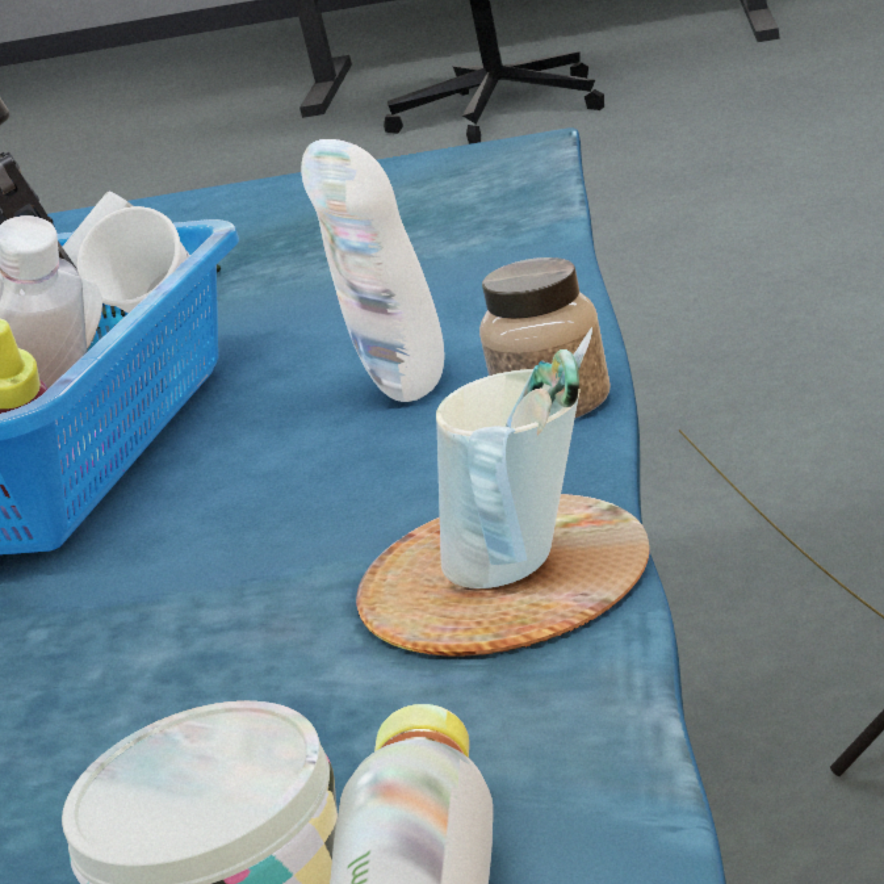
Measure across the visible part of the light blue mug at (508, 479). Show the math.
Real span ~ 11.6 cm
Opposite edges: (505, 372), (512, 583)
Span in pixels = sqrt((512 - 505)**2 + (583 - 372)**2) = 211 px
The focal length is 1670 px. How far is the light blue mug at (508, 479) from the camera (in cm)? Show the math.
Depth = focal length * real span / span in pixels = 1670 * 11.6 / 211 = 91.8 cm
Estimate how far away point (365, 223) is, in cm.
110.6
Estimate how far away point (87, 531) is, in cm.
107.1
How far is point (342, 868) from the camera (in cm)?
64.2
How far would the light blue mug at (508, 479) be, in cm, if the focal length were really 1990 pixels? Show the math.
Depth = focal length * real span / span in pixels = 1990 * 11.6 / 211 = 109.4 cm
